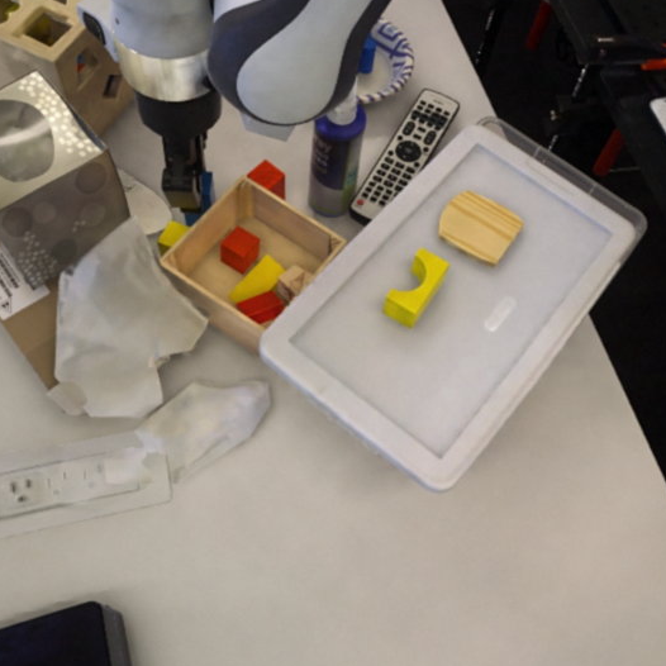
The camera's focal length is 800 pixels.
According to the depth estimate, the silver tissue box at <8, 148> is 0.672 metres from the camera.
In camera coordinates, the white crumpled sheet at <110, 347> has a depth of 0.726 metres.
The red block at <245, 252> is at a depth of 0.813 metres.
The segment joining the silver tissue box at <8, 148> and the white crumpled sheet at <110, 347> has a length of 0.186 metres.
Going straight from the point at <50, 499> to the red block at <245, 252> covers 0.292 metres.
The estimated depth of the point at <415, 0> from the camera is 1.043 metres.
